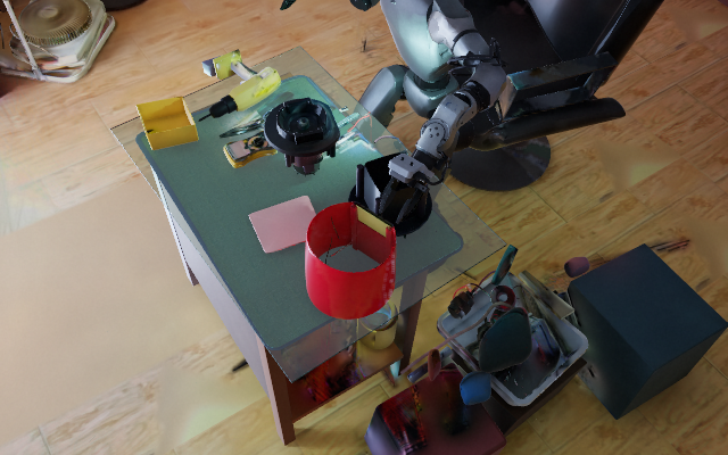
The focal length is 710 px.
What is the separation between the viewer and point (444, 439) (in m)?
1.809

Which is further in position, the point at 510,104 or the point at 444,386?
the point at 510,104

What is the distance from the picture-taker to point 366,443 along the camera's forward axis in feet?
6.638

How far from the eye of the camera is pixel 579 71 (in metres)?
2.060

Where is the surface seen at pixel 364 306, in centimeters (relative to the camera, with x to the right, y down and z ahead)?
(0.1, 16.3, 146.0)

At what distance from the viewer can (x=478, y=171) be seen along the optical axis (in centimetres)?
263.0

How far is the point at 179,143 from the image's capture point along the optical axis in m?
1.778

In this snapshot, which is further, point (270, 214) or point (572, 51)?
point (572, 51)

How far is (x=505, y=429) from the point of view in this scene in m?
1.955

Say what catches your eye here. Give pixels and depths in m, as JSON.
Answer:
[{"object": "yellow multimeter", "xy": [251, 145], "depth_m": 1.762}, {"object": "yellow-green cordless drill", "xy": [263, 87], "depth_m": 1.855}, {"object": "red housing", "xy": [361, 226], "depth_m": 1.514}, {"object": "yellow box", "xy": [170, 125], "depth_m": 1.814}, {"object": "black round motor housing", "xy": [292, 127], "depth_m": 1.633}]

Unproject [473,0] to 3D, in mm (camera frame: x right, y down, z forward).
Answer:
(383, -792, 2473)

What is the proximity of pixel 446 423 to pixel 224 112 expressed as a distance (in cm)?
98.8

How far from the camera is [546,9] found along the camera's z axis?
2.465 meters

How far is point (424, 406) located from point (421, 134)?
0.845 metres

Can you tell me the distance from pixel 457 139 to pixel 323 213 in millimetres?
521

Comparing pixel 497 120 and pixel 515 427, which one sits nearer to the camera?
pixel 515 427

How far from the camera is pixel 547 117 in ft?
7.120

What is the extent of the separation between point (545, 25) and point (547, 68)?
50.2cm
